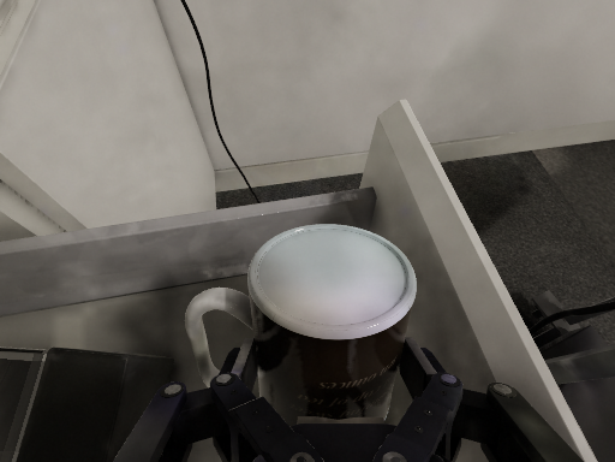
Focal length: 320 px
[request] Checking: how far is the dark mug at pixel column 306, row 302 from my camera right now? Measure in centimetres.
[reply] The camera is 14.4 cm from the dark mug at pixel column 306, row 302.
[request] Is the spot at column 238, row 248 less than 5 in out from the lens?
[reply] No
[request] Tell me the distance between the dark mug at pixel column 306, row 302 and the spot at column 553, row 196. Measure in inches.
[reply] Approximately 57.4 in.
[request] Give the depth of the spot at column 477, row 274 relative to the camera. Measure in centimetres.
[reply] The camera is 16.5 cm from the spot at column 477, row 274.
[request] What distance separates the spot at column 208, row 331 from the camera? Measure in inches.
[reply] About 10.8 in.
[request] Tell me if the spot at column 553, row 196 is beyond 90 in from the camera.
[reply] No
